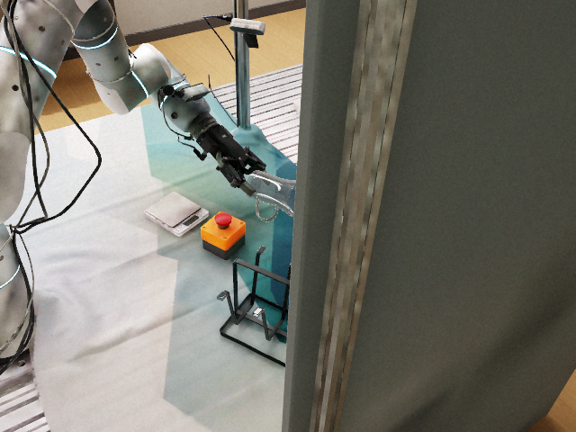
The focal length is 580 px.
1. Can you tell how far pixel (373, 317) is from the camera? Round it.
~76 cm.
2. Can you tell how far the black cup rack located at (236, 311) is from the camera? Round it.
~121 cm.
3. Can you tell how far the silver kitchen scale located at (178, 216) is from the camera? Round it.
~142 cm.
4. Can you tell how far the clear container located at (265, 184) is from the camera? Round it.
~138 cm.
5. Can you tell how far the orange box located at (232, 232) is from the camera? Round it.
~132 cm.
